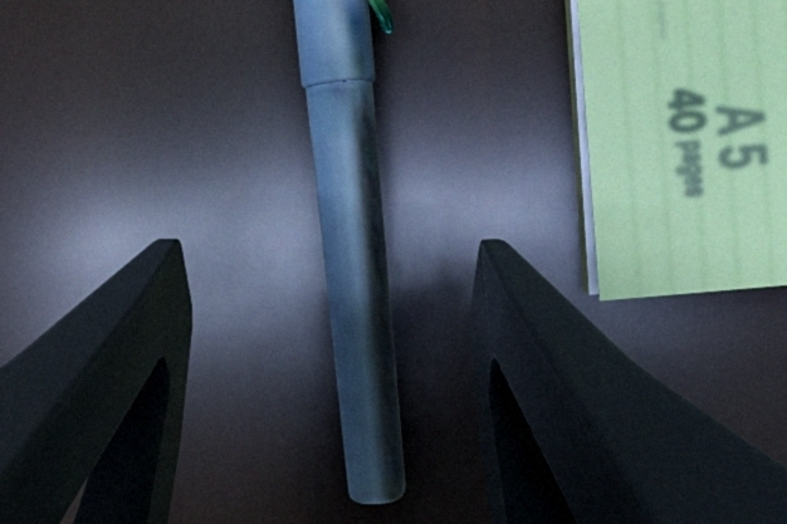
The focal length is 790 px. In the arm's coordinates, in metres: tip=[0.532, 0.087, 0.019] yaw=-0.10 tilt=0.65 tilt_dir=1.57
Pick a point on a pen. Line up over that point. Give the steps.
Pen: pixel (347, 270)
Where the gripper would land: (351, 252)
Error right in the image ~ -0.001 m
Error up in the image ~ -0.003 m
Image right, in the arm's axes = (cos(yaw), sin(yaw)) = (cos(-0.10), sin(-0.10)) = (0.995, -0.100)
Image up, in the arm's axes = (-sin(yaw), cos(yaw)) = (0.100, 0.995)
Move = error right * image right + error up * image up = -0.001 * (0.995, -0.100) + (-0.003) * (0.100, 0.995) = (-0.001, -0.003) m
New position = tip + move = (0.532, 0.087) + (-0.001, -0.003) = (0.531, 0.084) m
Distance to move = sqrt((-0.001)**2 + (-0.003)**2) = 0.003 m
Already lined up (within 0.02 m)? 0.003 < 0.02, so yes
